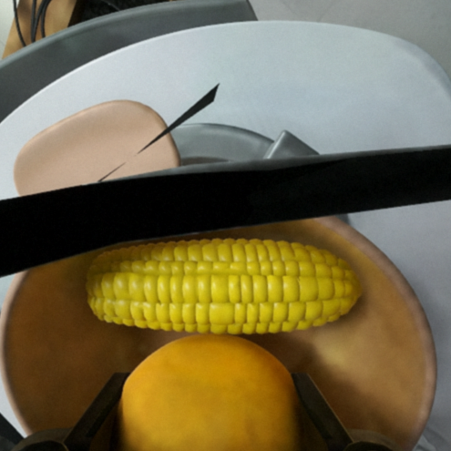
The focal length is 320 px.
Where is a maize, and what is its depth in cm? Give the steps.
Location: (185, 284)
Edges: (85, 286), (361, 286)
Span in pixels = 361 - 85 = 276 px
Physical span: about 8.5 cm
Depth = focal length * physical span / span in pixels = 320 * 8.5 / 276 = 9.9 cm
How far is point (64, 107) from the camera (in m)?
0.14
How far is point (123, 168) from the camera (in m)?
0.07
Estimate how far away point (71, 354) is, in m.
0.12
